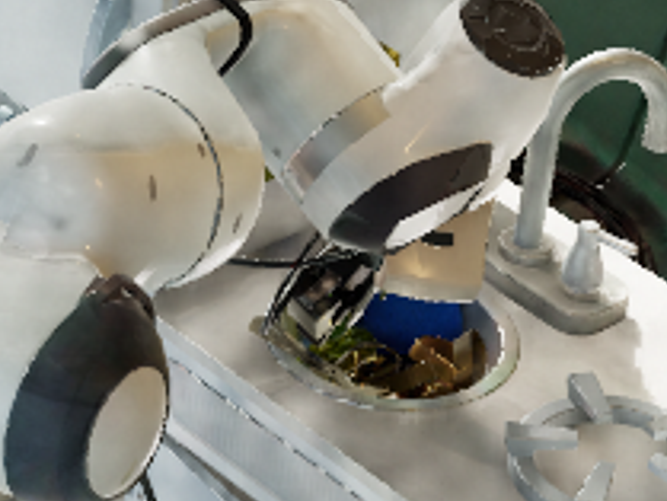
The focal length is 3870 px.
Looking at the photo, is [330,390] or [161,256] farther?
[330,390]

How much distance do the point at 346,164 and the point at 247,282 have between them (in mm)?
331

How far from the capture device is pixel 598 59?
8.160ft

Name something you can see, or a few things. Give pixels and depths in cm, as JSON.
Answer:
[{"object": "round basin", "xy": [502, 330], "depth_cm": 250.8}]

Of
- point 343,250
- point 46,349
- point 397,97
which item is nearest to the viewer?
point 46,349

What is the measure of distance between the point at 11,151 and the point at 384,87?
1.149 feet

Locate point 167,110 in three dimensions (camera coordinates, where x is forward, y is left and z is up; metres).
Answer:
(1.998, 0.086, 0.073)

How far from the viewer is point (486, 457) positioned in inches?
94.42

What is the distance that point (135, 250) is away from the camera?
1954 mm

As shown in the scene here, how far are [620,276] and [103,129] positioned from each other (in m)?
0.702

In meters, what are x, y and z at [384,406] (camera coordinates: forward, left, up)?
(2.428, -0.032, -0.098)

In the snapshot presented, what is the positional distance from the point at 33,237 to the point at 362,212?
0.331 meters

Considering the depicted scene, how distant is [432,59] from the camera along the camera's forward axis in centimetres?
223.0

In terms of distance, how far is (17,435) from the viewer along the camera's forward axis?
1.867 m

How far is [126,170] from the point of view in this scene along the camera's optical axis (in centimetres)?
194.3

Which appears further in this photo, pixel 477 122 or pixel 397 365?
pixel 397 365

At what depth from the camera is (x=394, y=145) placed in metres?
2.211

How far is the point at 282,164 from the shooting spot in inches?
88.12
